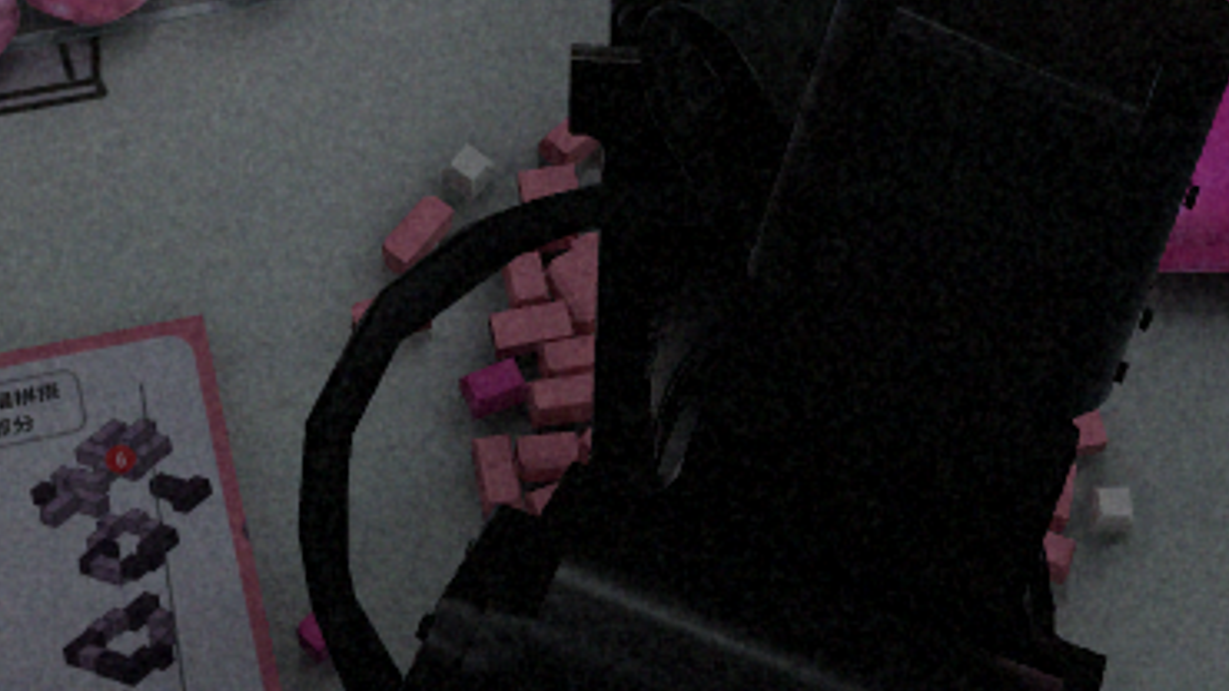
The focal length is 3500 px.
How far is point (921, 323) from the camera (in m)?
0.47
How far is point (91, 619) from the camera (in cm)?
70.4
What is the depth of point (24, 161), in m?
0.76
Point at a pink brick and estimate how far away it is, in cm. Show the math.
Position in the image: (509, 330)
Edge pixels: (492, 337), (571, 321)
Apparent size = √((571 − 492)² + (337 − 321)²) = 81 px
Physical size ≈ 1.7 cm
Depth = focal length × physical size ÷ apparent size = 3500 × 1.7 ÷ 81 = 73.5 cm
